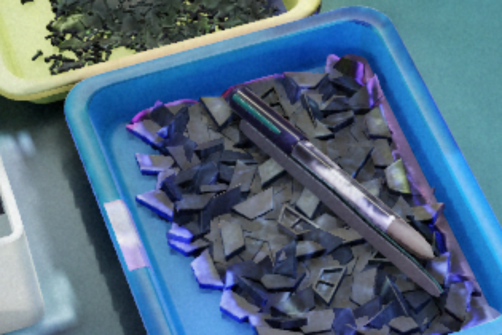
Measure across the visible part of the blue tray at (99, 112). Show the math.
True span ~ 17.9 cm
Edge pixels: (125, 274), (458, 147)
Span in the image = sqrt((458 - 125)**2 + (274 - 147)**2) = 356 px
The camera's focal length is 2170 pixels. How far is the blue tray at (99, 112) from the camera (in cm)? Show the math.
Depth = focal length * true span / span in the image = 2170 * 17.9 / 356 = 109.1 cm
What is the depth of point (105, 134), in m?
1.124
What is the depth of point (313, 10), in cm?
114.7
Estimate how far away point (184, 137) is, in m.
1.111
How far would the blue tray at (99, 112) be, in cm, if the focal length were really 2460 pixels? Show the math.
Depth = focal length * true span / span in the image = 2460 * 17.9 / 356 = 123.7 cm
